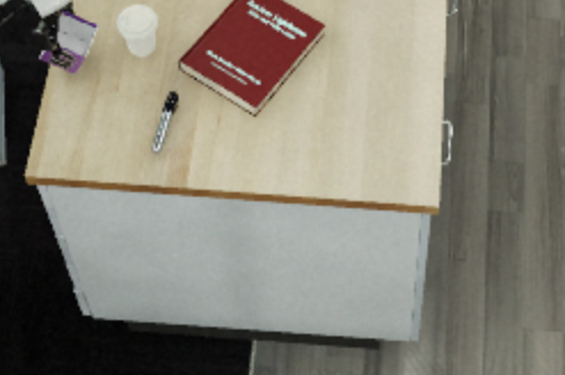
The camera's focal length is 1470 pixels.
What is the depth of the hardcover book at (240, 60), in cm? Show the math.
Actual size ~ 24.4 cm
Endpoints: (215, 91), (287, 4)
Size in the image = sqrt((287 - 215)**2 + (91 - 4)**2) = 113 px
Depth = focal length * actual size / size in the image = 1470 * 24.4 / 113 = 317.4 cm
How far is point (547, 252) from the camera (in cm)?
371.6
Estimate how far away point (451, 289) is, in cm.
366.5
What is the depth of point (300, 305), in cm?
335.3
